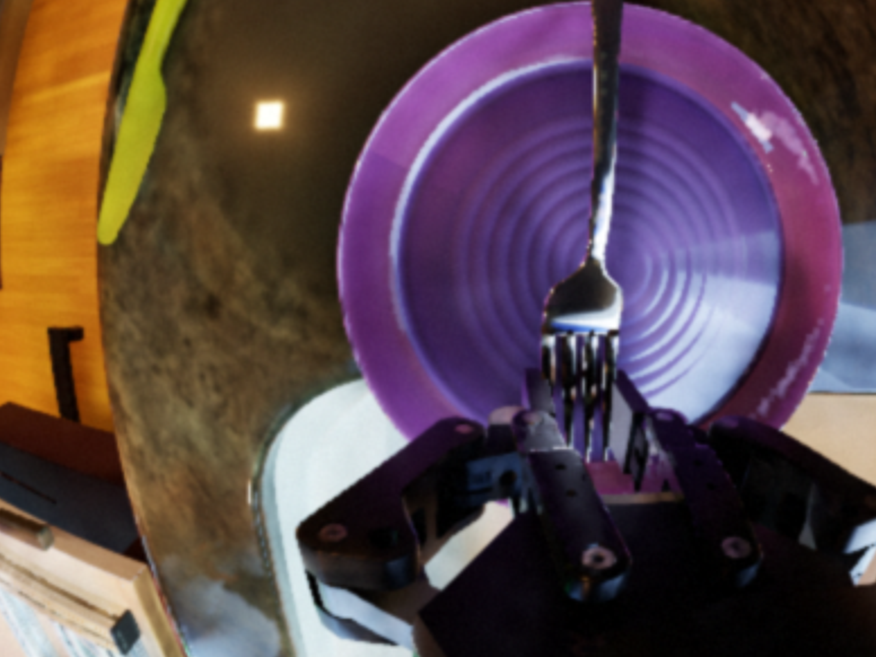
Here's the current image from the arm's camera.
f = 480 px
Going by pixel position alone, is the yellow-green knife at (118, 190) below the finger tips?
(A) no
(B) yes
(A)
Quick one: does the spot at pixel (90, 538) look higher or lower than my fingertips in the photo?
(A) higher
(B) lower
(B)
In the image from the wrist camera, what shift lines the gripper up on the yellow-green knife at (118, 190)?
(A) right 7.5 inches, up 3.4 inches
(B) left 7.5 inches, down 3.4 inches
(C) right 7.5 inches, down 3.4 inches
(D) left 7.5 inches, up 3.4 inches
(D)
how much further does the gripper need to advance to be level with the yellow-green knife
0.4 inches.
